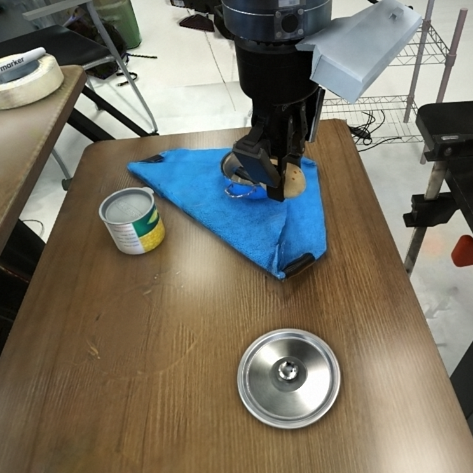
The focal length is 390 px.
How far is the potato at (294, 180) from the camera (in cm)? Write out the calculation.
Physical span ≈ 3.7 cm
Edges: (294, 164), (294, 197)
Span in pixels = 197 - 164 = 33 px
Distance = focal length × physical span / span in pixels = 390 × 3.7 / 33 = 43.7 cm
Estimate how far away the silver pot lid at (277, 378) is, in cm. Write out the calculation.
Physical span ≈ 9.9 cm
Edges: (237, 378), (340, 378)
Span in pixels = 340 - 237 = 103 px
Distance = focal length × physical span / span in pixels = 390 × 9.9 / 103 = 37.5 cm
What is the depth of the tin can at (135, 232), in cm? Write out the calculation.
Physical span ≈ 6.2 cm
Edges: (113, 240), (162, 223)
Span in pixels = √((162 - 113)² + (240 - 223)²) = 52 px
Distance = focal length × physical span / span in pixels = 390 × 6.2 / 52 = 46.5 cm
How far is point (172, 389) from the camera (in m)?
0.378
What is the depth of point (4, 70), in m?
0.510
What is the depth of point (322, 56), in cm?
26.6
